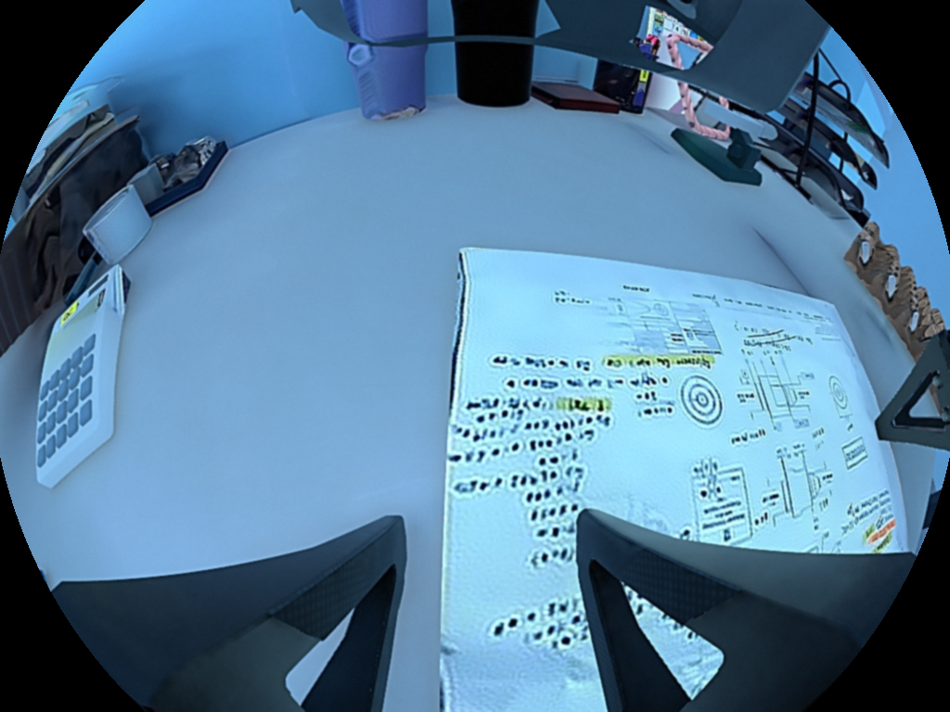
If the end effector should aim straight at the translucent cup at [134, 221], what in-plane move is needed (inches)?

Left 12.0 inches, then up 6.1 inches.

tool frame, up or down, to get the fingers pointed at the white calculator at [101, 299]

Up.

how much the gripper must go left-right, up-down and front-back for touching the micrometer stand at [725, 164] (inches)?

Right 10.3 inches, then up 9.0 inches, then forward 7.6 inches.

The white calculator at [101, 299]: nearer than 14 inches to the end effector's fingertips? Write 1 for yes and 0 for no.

1

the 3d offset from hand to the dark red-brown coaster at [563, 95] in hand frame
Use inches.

Right 4.0 inches, then up 12.9 inches, then forward 10.7 inches.

